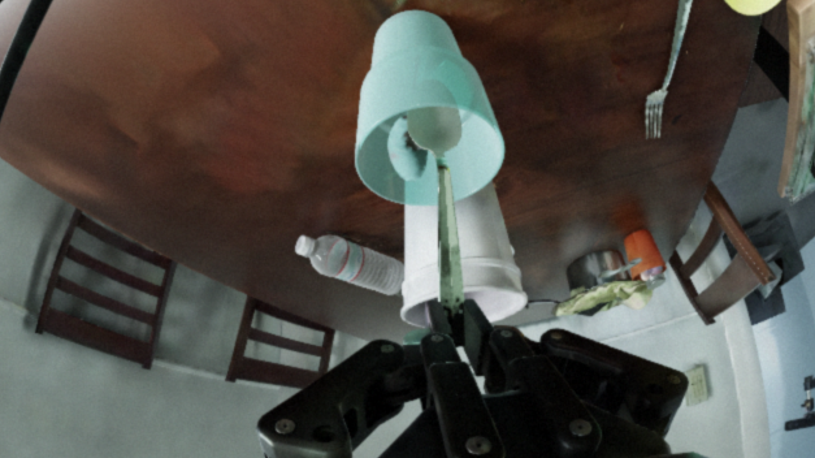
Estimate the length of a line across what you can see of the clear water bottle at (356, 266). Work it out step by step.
Real size ≈ 6.0 cm
Edges: (351, 283), (363, 247)
Size in the image = √((363 − 351)² + (283 − 247)²) = 38 px
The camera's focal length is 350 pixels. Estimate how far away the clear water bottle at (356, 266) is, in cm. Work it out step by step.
Distance = focal length × real size ÷ size in the image = 350 × 6.0 ÷ 38 = 55.3 cm
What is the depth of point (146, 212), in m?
0.456
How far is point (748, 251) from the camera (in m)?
0.391
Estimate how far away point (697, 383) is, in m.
0.713
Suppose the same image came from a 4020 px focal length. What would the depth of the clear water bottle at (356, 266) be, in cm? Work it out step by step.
Distance = focal length × real size ÷ size in the image = 4020 × 6.0 ÷ 38 = 634.7 cm
